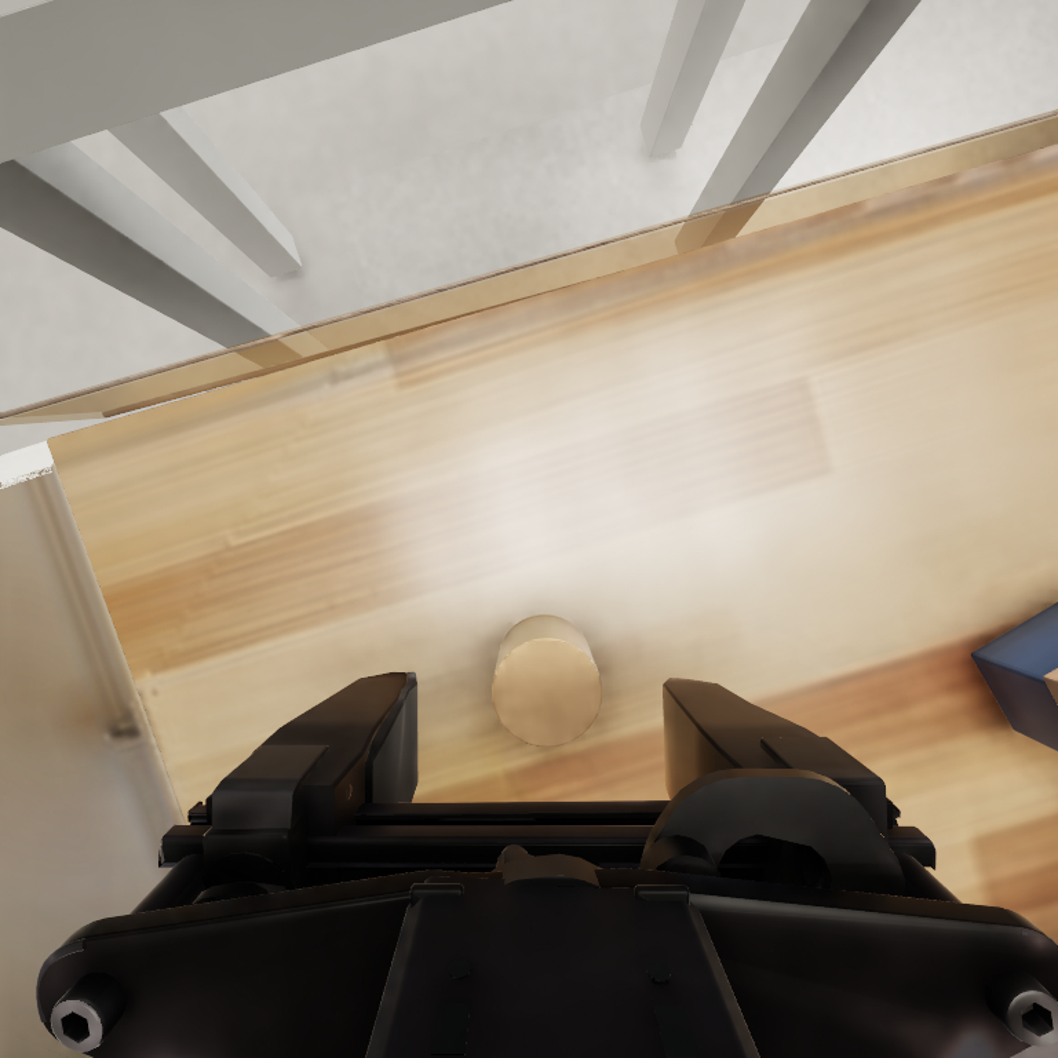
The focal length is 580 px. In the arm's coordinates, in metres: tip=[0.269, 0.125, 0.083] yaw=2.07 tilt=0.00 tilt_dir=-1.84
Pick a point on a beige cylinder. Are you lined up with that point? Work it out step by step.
Beige cylinder: at (529, 678)
Spot straight below the gripper: (538, 688)
Error right in the image ≈ -0.003 m
Error up in the image ≈ 0.003 m
Image right, in the arm's axes = (cos(yaw), sin(yaw)) = (cos(2.07), sin(2.07)) = (-0.479, 0.878)
Image up, in the arm's axes = (-sin(yaw), cos(yaw)) = (-0.878, -0.479)
Move = error right * image right + error up * image up = -0.003 * (-0.479, 0.878) + 0.003 * (-0.878, -0.479) = (-0.001, -0.004) m
Target = tip + move = (0.269, 0.125) + (-0.001, -0.004) = (0.268, 0.121) m
Length of the move = sqrt((-0.001)^2 + (-0.004)^2) = 0.004 m
Lined up (within 0.02 m)? 0.004 < 0.02, so yes
